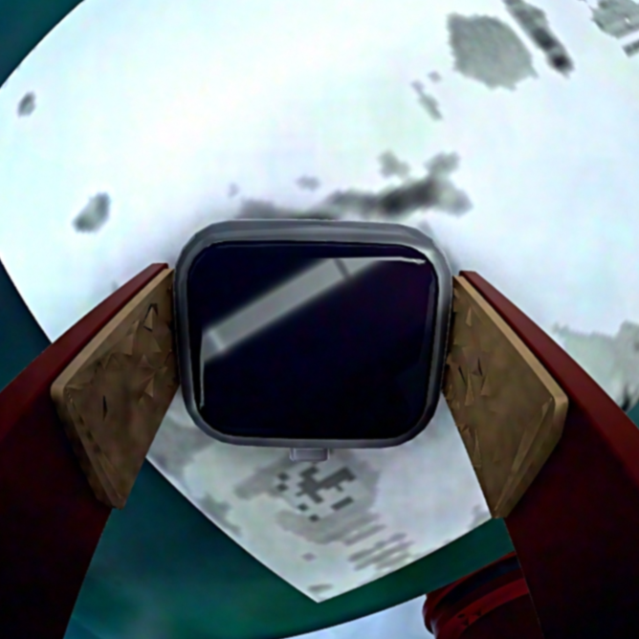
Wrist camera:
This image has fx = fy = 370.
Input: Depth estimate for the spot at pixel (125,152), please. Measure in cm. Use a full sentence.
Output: From where the picture was taken, the spot at pixel (125,152) is about 7.1 cm away.
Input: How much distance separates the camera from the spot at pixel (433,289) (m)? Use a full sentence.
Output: Measured from the camera, the spot at pixel (433,289) is 0.061 m away.
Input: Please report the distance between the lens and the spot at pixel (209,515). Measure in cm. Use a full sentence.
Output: The camera is separated from the spot at pixel (209,515) by 9.3 cm.
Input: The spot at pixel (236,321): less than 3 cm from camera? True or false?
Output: false
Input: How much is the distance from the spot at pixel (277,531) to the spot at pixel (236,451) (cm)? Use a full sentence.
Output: The direct distance between the spot at pixel (277,531) and the spot at pixel (236,451) works out to 3.0 cm.
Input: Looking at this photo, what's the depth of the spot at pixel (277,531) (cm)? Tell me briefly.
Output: The depth of the spot at pixel (277,531) is 9.5 cm.
